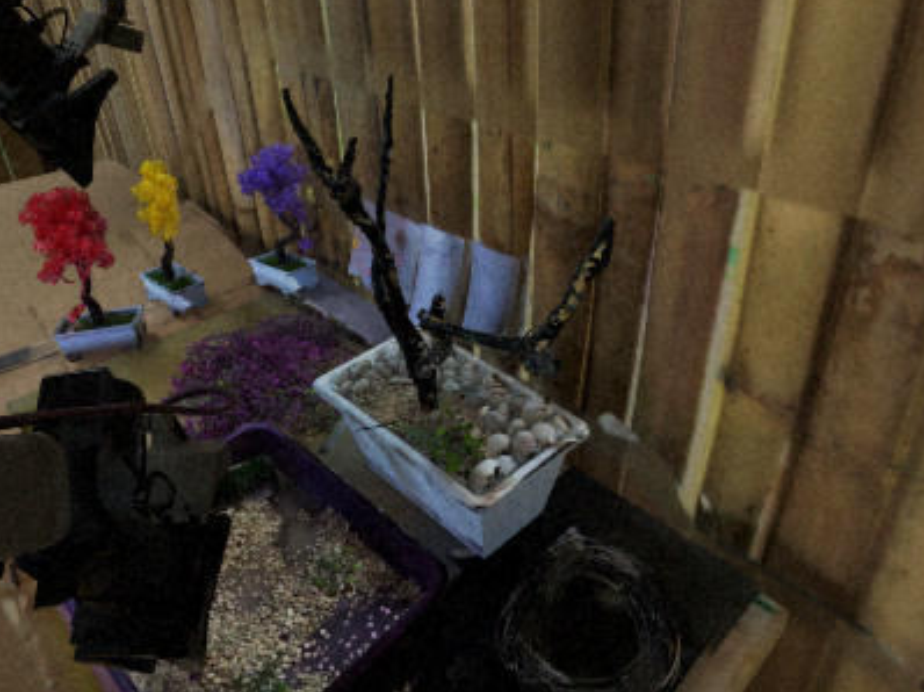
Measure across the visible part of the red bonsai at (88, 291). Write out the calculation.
Physical span ≈ 22.3 cm
Opposite edges: (55, 187), (107, 348)
Span in the image = sqrt((107 - 55)^2 + (348 - 187)^2) = 169 px
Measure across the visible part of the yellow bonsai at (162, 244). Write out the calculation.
Physical span ≈ 22.6 cm
Opposite edges: (141, 164), (182, 315)
Span in the image = sqrt((182 - 141)^2 + (315 - 164)^2) = 156 px
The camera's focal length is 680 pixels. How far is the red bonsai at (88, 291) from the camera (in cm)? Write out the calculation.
Depth = focal length * physical span / span in the image = 680 * 22.3 / 169 = 89.7 cm
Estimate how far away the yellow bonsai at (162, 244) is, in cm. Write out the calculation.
Depth = focal length * physical span / span in the image = 680 * 22.6 / 156 = 98.5 cm
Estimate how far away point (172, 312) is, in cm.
101.9
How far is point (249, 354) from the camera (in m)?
0.83
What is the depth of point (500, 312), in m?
0.85
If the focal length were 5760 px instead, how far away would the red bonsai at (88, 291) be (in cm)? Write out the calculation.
Depth = focal length * physical span / span in the image = 5760 * 22.3 / 169 = 760.0 cm
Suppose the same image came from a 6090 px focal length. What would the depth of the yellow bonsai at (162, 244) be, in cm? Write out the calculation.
Depth = focal length * physical span / span in the image = 6090 * 22.6 / 156 = 882.3 cm
